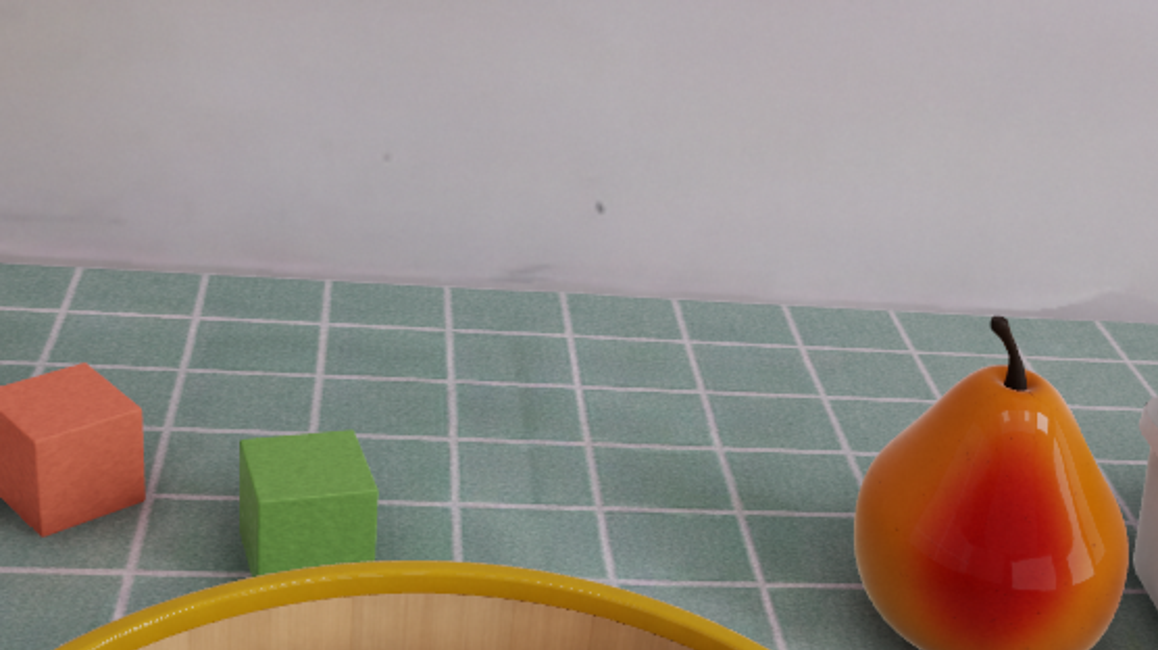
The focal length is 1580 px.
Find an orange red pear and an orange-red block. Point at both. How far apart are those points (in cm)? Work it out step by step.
Orange red pear: at (975, 509), depth: about 43.2 cm
Orange-red block: at (76, 465), depth: about 46.1 cm
Offset across the image: about 25.7 cm
Depth offset = 46.1 - 43.2 = 2.9 cm
Distance = sqrt(offset across the image^2 + depth offset^2) = sqrt(25.7^2 + 2.9^2) = 25.9 cm
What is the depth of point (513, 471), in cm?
52.7
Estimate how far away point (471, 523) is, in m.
0.50
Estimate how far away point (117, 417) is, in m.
0.47
